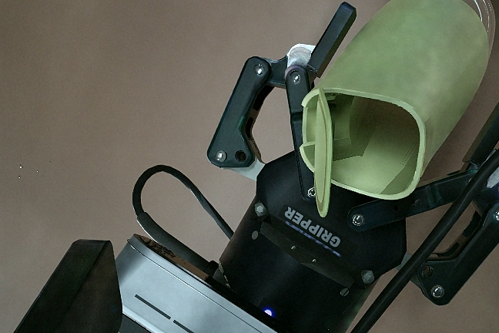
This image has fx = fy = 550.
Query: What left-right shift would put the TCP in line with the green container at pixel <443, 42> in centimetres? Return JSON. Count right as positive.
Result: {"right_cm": 6}
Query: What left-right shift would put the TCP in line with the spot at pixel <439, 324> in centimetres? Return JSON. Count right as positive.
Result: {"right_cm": 12}
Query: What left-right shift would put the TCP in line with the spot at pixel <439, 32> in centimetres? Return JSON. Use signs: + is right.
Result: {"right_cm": 6}
